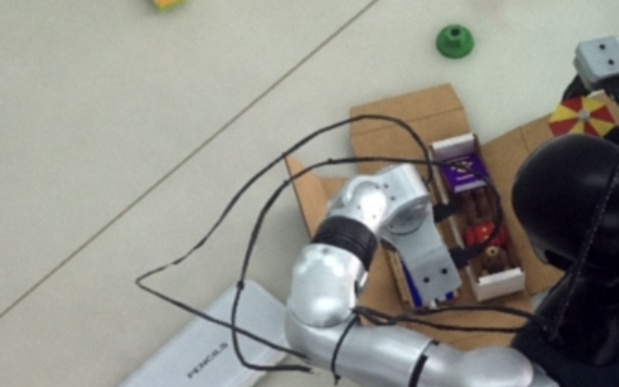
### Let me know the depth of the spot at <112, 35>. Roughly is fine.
Approx. 3.7 m

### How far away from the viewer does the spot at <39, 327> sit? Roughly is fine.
Approx. 3.5 m

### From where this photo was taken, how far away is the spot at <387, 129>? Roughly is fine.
Approx. 3.6 m

